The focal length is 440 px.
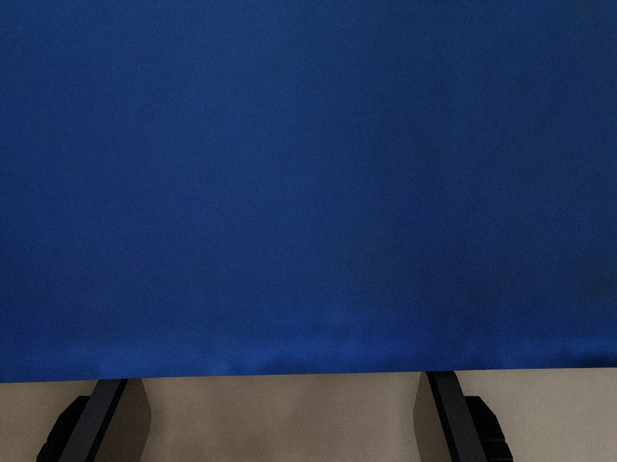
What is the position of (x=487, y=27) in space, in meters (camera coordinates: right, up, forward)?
(0.034, 0.039, 0.084)

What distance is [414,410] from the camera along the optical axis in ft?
0.36

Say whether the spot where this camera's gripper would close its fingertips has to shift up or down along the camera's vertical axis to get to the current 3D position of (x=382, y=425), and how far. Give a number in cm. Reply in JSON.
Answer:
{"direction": "down", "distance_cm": 1.8}

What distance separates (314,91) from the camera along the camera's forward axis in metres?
0.08

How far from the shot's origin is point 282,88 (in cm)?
8.1

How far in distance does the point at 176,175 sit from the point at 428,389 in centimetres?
7.0

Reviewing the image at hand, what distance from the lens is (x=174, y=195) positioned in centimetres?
8.0

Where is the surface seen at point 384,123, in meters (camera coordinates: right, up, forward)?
(0.014, 0.020, 0.083)

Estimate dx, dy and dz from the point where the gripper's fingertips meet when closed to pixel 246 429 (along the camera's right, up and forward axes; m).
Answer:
(-0.011, -0.017, 0.018)

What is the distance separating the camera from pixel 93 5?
0.08 meters

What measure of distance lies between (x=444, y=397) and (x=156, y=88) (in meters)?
0.09

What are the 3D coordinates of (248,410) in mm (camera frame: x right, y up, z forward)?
(-17, -51, 126)

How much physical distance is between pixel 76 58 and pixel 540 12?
86 millimetres

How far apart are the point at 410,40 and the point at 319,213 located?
3.7 centimetres

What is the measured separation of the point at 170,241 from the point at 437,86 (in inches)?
2.27

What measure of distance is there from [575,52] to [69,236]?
102 millimetres

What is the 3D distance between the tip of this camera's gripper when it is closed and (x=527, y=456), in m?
0.09

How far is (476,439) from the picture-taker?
0.09m

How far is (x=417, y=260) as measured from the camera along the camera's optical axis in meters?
0.09

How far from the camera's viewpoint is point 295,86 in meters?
0.08

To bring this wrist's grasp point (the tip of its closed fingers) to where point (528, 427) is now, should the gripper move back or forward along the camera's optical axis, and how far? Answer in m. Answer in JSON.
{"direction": "forward", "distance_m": 0.028}

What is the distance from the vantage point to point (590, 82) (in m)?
0.09
